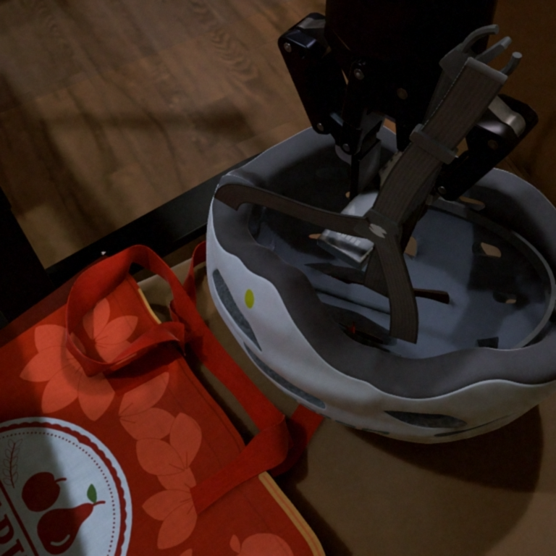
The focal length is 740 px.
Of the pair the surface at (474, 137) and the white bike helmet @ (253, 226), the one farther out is the white bike helmet @ (253, 226).
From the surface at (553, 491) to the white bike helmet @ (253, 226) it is 0.27 m.
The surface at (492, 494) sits 0.49 m from the camera.
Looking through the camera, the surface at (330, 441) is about 0.50 m away.
